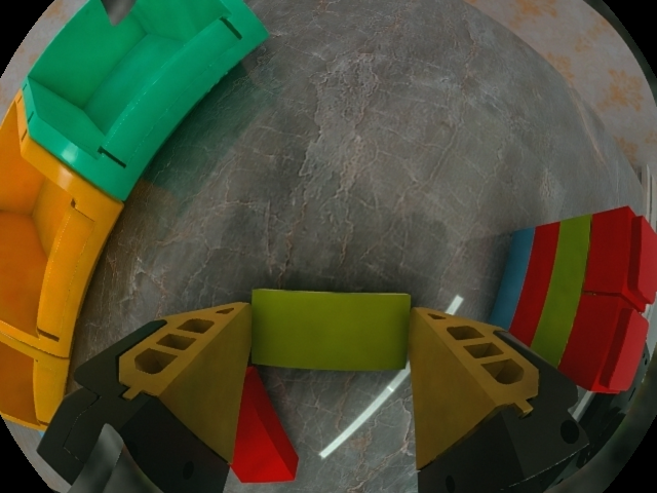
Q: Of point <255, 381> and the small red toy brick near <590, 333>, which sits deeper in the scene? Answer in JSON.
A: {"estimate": "point <255, 381>"}
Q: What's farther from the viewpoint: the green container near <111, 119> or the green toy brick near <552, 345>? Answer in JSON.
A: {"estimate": "green container"}
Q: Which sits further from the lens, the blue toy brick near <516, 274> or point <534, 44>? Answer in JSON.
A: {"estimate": "point <534, 44>"}
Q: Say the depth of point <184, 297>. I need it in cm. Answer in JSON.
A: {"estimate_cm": 12.1}
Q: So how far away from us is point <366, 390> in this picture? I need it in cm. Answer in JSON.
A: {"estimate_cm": 11.5}
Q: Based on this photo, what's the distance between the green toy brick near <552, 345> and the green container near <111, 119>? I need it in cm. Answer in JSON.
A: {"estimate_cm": 29.8}
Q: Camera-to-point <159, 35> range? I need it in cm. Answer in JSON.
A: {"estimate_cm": 13.5}
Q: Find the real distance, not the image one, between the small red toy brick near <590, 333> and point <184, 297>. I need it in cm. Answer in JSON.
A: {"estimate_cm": 18.2}
